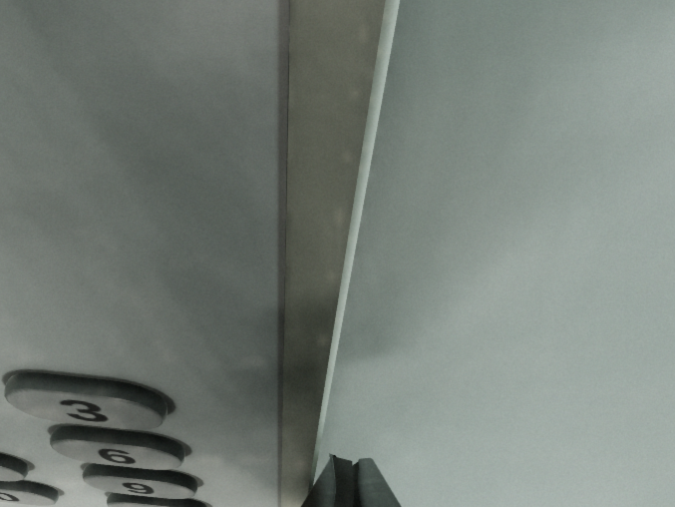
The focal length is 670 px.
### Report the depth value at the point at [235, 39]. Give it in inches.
Around 1.4in.

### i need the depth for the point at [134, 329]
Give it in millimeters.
Around 65mm.

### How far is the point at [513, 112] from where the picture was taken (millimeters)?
Around 105mm.

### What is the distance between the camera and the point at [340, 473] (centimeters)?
Around 12.3cm.

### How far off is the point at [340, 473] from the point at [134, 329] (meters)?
Around 0.070m.

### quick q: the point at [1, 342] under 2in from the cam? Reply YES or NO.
NO.

